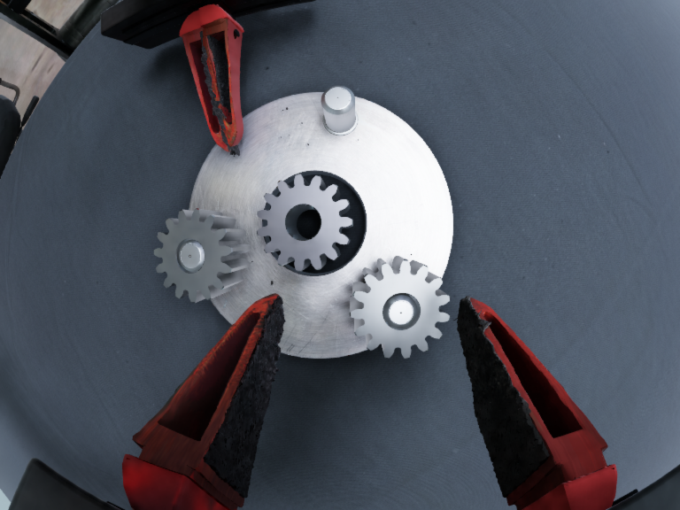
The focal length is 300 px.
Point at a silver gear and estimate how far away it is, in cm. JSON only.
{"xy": [367, 307], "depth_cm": 12.1}
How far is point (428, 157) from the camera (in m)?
0.141
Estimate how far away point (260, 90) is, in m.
0.150
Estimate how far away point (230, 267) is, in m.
0.123
